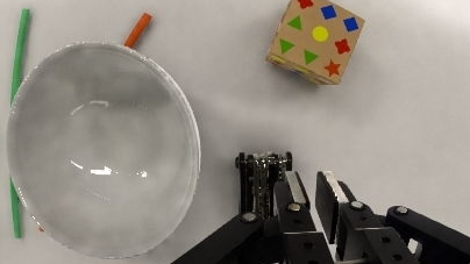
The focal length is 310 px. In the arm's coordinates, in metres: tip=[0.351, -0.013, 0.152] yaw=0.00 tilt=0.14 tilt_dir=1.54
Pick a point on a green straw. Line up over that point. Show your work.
Green straw: at (22, 26)
Where the gripper would land: (281, 150)
Offset right in the picture ≈ -0.247 m
Offset up in the picture ≈ 0.138 m
Picture right, in the arm's axes = (cos(yaw), sin(yaw)) = (cos(0.00), sin(0.00)) = (1.000, 0.000)
Picture up, in the arm's axes = (-sin(yaw), cos(yaw)) = (0.000, 1.000)
Move = offset right × picture right + offset up × picture up = -0.247 × (1.000, 0.000) + 0.138 × (0.000, 1.000) = (-0.247, 0.138) m
Target = tip + move = (0.351, -0.013) + (-0.247, 0.138) = (0.104, 0.125) m
Length of the move = √((-0.247)² + 0.138²) = 0.283 m
Already lined up (within 0.02 m)? 0.283 ≥ 0.02, so no
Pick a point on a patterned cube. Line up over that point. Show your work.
Patterned cube: at (312, 43)
Where the gripper would land: (281, 150)
Offset right in the picture ≈ 0.015 m
Offset up in the picture ≈ 0.086 m
Picture right, in the arm's axes = (cos(yaw), sin(yaw)) = (cos(0.00), sin(0.00)) = (1.000, 0.000)
Picture up, in the arm's axes = (-sin(yaw), cos(yaw)) = (0.000, 1.000)
Move = offset right × picture right + offset up × picture up = 0.015 × (1.000, 0.000) + 0.086 × (0.000, 1.000) = (0.015, 0.086) m
Target = tip + move = (0.351, -0.013) + (0.015, 0.086) = (0.366, 0.073) m
Length of the move = √(0.015² + 0.086²) = 0.087 m
Already lined up (within 0.02 m)? 0.087 ≥ 0.02, so no
